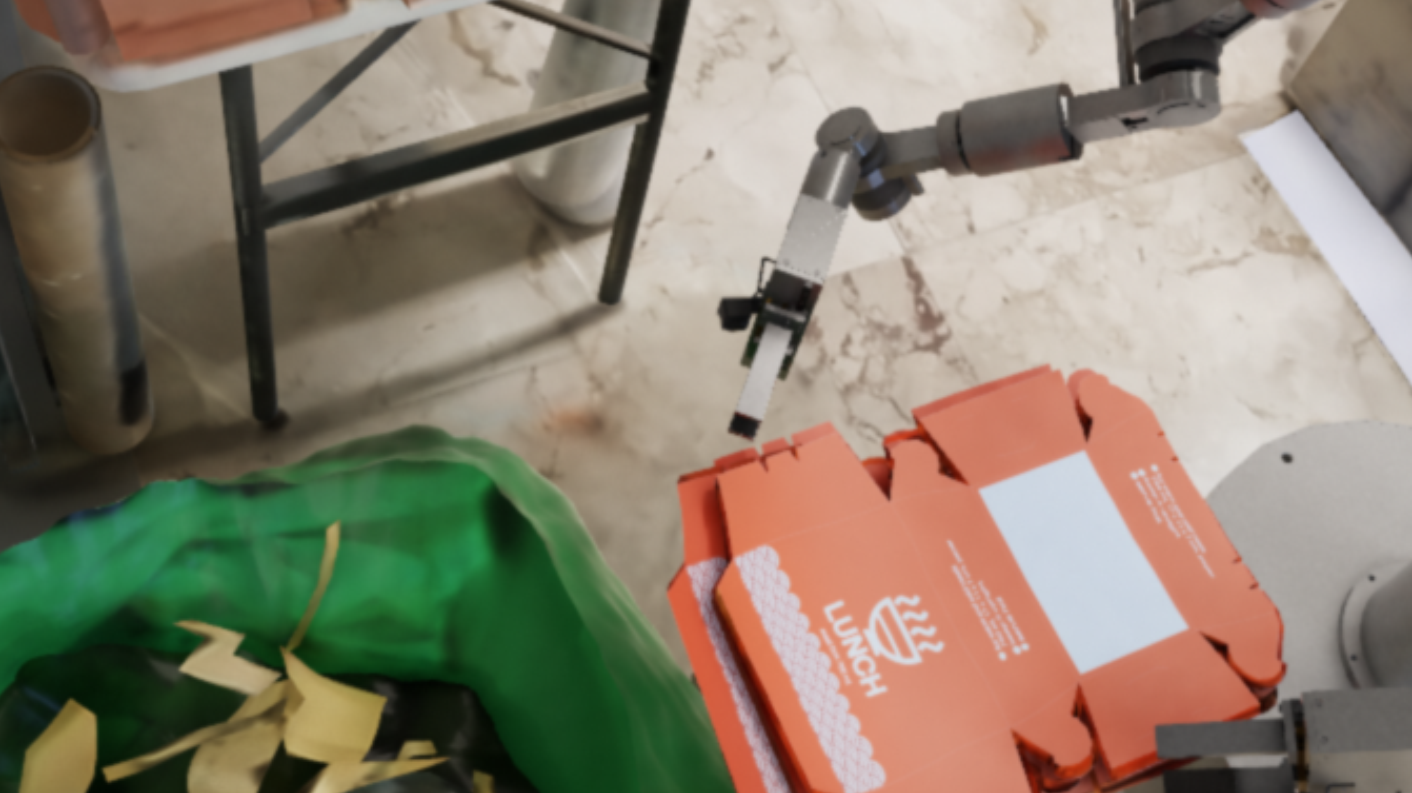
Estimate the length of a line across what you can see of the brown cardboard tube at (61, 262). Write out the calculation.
Real size ≈ 9.1 cm
Edges: (23, 270), (125, 249)
Size in the image = √((125 - 23)² + (270 - 249)²) = 104 px
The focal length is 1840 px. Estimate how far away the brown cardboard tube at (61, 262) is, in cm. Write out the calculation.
Depth = focal length × real size / size in the image = 1840 × 9.1 / 104 = 161.0 cm
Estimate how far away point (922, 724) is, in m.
1.404
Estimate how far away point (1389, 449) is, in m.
1.900
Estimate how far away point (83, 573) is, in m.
1.549
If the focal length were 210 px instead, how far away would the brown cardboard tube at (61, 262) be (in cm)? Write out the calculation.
Depth = focal length × real size / size in the image = 210 × 9.1 / 104 = 18.4 cm
